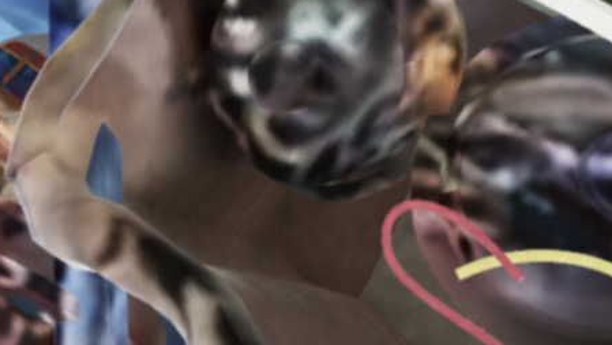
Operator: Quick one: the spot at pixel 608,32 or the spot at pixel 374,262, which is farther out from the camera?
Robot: the spot at pixel 374,262
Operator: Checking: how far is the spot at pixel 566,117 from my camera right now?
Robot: 26.3 centimetres
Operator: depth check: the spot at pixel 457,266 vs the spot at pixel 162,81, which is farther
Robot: the spot at pixel 162,81
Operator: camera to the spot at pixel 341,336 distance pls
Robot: 31.8 centimetres
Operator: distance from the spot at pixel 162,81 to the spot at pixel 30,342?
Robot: 11.0 centimetres
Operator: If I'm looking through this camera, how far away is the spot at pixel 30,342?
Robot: 30.2 centimetres
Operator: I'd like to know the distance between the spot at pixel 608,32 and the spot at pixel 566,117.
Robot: 6.5 centimetres
